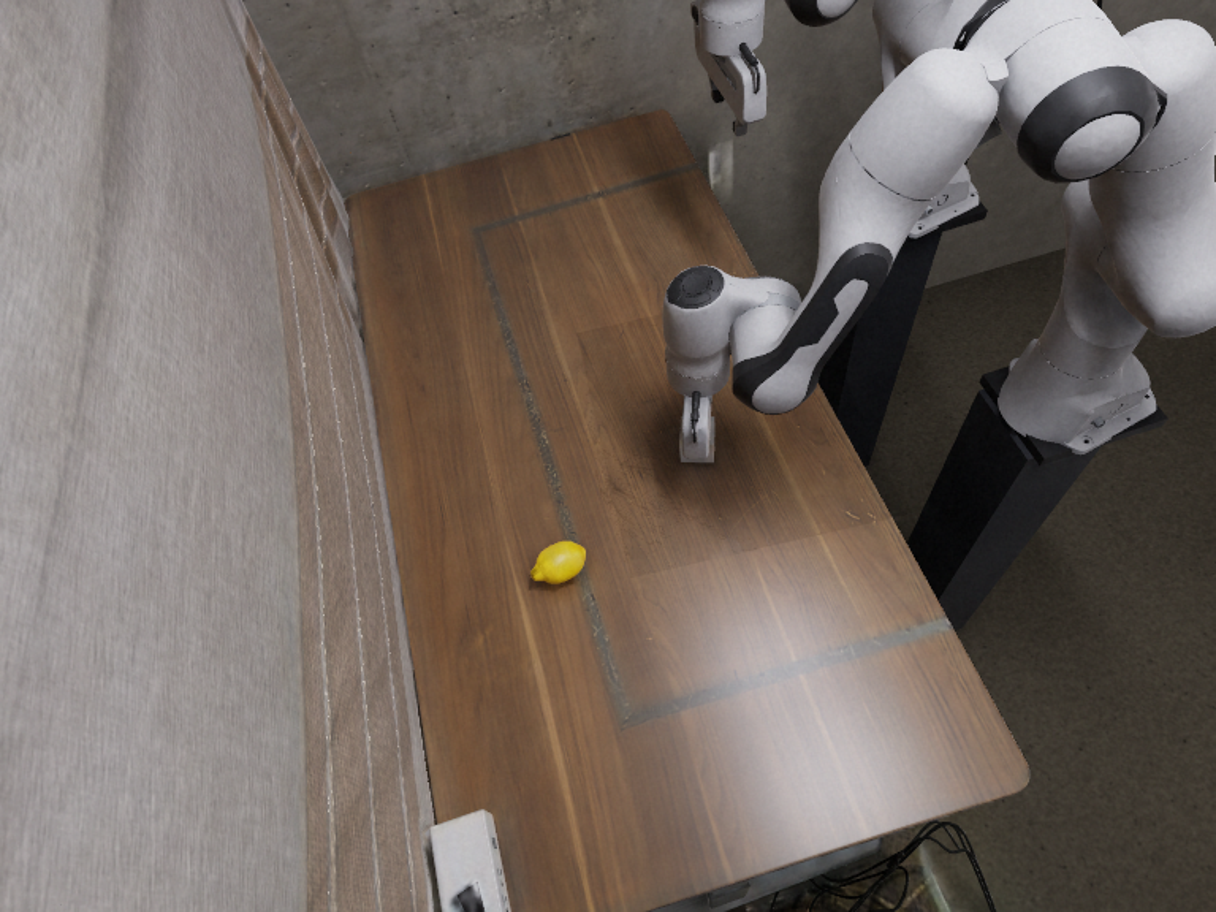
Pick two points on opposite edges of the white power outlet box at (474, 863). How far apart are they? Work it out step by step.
Physical size: about 7.7 cm
Opposite edges: (435, 871), (500, 859)
Size in pixels = sqrt((500 - 435)^2 + (871 - 859)^2) = 66 px
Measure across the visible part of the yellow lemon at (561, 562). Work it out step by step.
Physical size: about 6.9 cm
Opposite edges: (537, 562), (584, 562)
Size in pixels = 584 - 537 = 47 px
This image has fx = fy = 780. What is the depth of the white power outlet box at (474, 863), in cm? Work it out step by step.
Distance from the camera = focal length * physical size / size in pixels = 780 * 7.7 / 66 = 91.0 cm
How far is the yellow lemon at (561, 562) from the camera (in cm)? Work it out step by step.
Distance from the camera = focal length * physical size / size in pixels = 780 * 6.9 / 47 = 114.5 cm
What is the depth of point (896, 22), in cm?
120.1
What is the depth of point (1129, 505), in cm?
204.3
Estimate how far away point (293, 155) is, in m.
1.375
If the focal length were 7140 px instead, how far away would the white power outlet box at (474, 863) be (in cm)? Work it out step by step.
Distance from the camera = focal length * physical size / size in pixels = 7140 * 7.7 / 66 = 833.0 cm
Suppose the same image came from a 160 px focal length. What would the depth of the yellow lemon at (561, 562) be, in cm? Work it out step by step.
Distance from the camera = focal length * physical size / size in pixels = 160 * 6.9 / 47 = 23.5 cm
